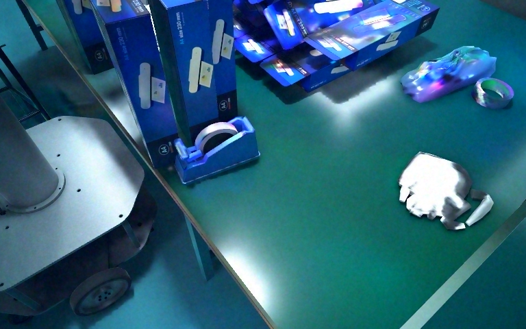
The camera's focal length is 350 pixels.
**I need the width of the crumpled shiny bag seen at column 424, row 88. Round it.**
About 10 cm

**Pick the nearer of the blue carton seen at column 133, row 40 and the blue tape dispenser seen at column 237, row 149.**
The blue carton

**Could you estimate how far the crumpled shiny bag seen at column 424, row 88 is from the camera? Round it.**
About 98 cm

